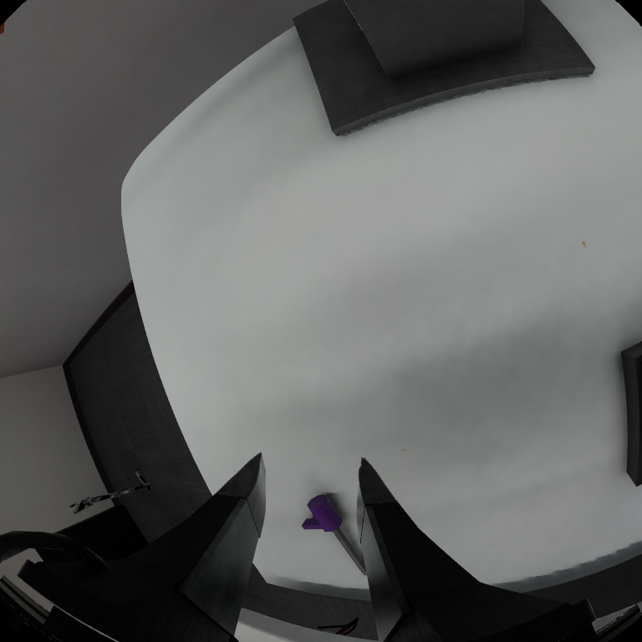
lens-to-point (131, 381) distance (centimetres): 159.4
point (578, 471) z-depth (centimetres): 11.9
the purple-headed fastener located at (320, 512) to point (7, 238) dist (centimetres): 111.4
